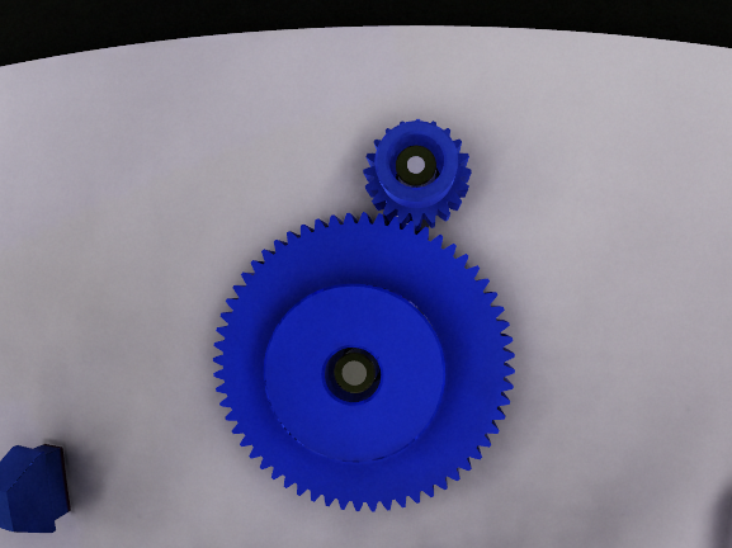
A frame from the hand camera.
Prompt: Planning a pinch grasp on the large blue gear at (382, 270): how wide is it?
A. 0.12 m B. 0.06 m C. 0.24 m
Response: B

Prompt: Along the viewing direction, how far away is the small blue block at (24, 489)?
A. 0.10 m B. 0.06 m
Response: A

